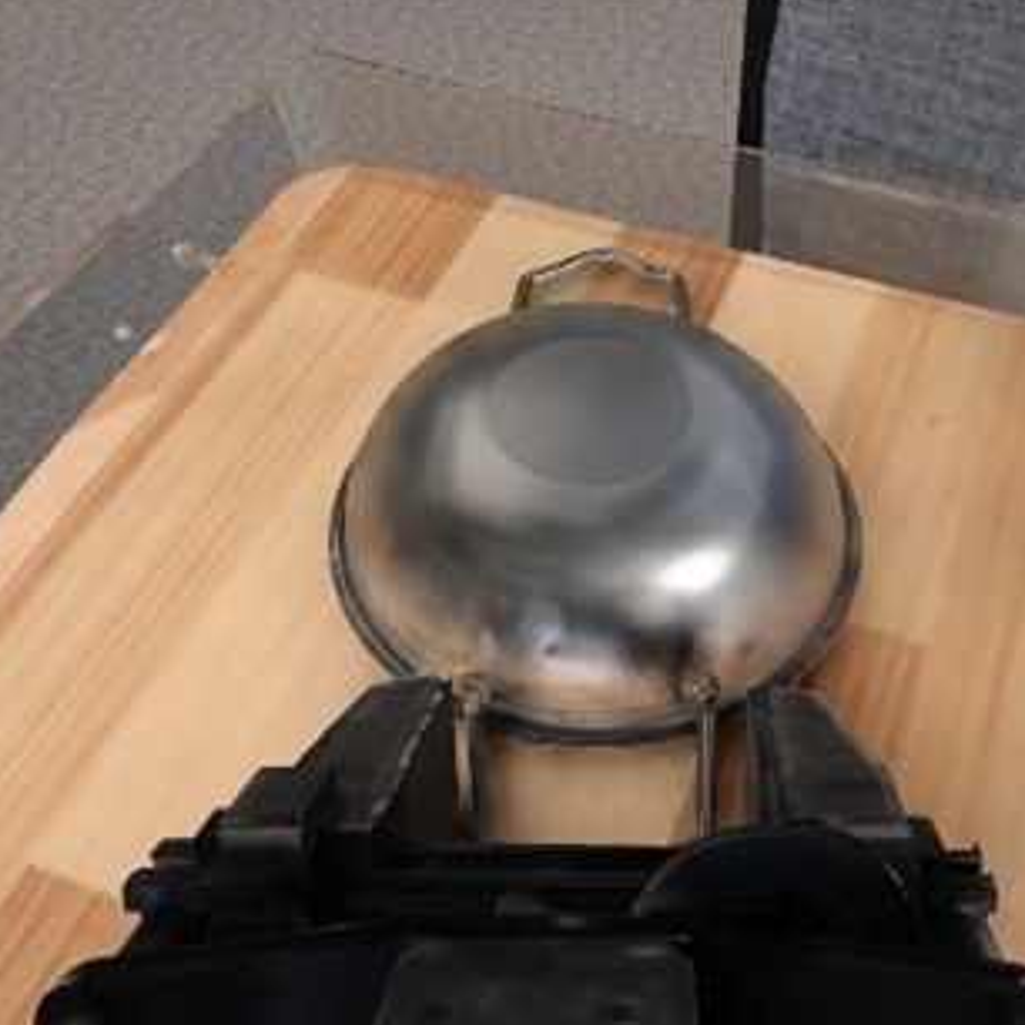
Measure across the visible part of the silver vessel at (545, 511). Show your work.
Real span ≈ 8.1 cm
Edge pixels: (422, 362), (723, 726)
Span in pixels = √((723 − 422)² + (726 − 362)²) = 472 px
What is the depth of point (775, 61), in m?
0.24
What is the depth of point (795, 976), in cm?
10.9
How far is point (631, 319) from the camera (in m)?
0.20
